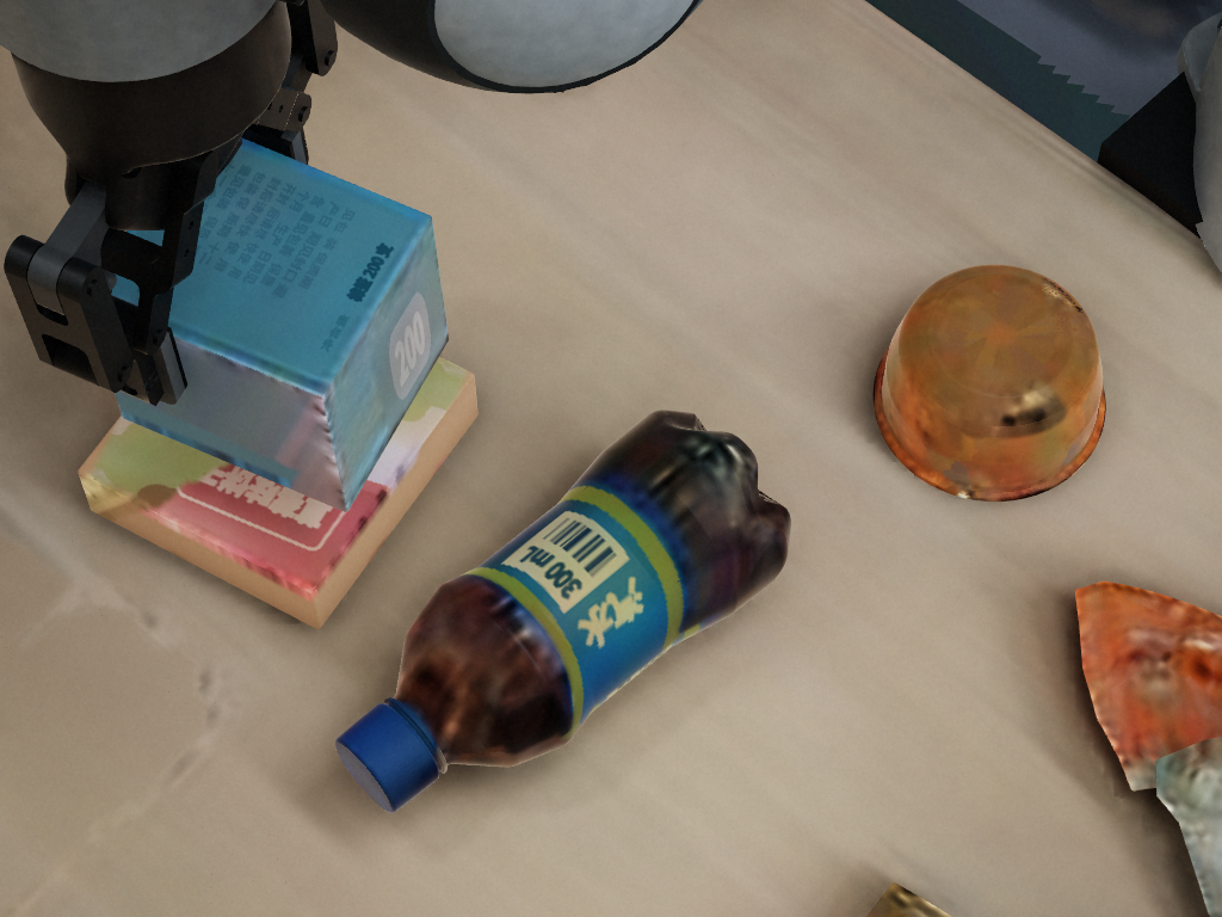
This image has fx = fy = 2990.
Kindly provide the distance between the cola bottle at <535, 654> and the translucent orange cup at <956, 357>. approximately 18.0 cm
In this image, is the cola bottle at <535, 654> narrower than 14 cm? yes
The translucent orange cup width? approximately 8.1 cm
How long is the cola bottle at <535, 654>, as best you can tell? approximately 13.6 cm
